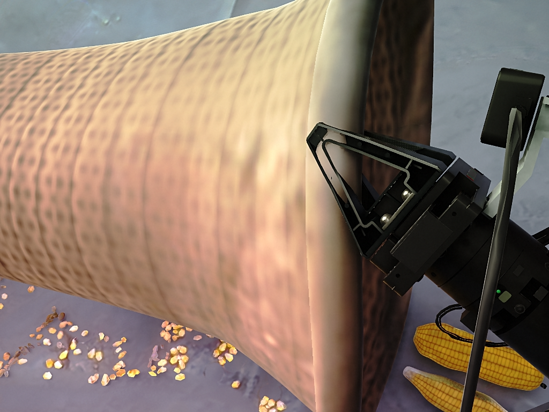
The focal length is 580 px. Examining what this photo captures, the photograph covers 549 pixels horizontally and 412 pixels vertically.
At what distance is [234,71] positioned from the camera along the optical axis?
0.463 meters

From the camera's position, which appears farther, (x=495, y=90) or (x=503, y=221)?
(x=495, y=90)

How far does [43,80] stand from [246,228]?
0.279 metres

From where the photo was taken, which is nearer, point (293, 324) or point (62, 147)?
point (293, 324)

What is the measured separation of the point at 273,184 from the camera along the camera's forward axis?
413mm

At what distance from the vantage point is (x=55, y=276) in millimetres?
584

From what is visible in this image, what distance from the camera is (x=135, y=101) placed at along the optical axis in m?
0.497

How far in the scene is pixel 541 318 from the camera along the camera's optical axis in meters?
0.306

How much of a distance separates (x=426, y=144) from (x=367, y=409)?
1.160 ft

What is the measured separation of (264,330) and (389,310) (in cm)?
37.5

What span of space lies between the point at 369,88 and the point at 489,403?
417 mm

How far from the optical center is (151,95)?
1.615 ft

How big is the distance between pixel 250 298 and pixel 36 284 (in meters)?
0.281

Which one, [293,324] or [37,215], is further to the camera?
[37,215]

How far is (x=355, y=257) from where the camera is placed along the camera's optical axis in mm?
361

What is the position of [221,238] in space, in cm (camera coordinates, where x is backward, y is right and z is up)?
(-46.2, -4.2, -2.6)

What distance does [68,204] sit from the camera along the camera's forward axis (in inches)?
20.40

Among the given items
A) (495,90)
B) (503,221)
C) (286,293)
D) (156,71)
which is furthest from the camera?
(156,71)

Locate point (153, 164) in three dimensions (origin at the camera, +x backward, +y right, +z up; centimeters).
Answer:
(-47.9, -10.1, 3.4)

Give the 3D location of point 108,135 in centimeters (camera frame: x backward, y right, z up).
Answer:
(-49.8, -14.3, 6.0)

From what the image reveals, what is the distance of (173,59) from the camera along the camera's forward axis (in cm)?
50.7

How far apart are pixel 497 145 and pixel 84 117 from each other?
1.168 ft

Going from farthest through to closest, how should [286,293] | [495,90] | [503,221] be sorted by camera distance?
[286,293] > [495,90] > [503,221]
